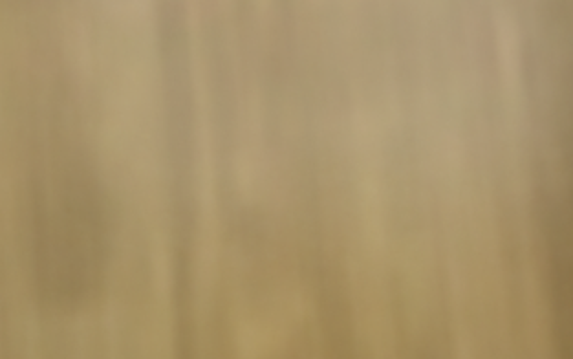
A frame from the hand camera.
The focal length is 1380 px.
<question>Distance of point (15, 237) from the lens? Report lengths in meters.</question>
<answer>0.205 m</answer>
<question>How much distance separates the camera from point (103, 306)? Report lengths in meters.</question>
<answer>0.202 m</answer>
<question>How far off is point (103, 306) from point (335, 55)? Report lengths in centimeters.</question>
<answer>5.0 cm</answer>
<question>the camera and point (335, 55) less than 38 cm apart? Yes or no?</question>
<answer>Yes</answer>
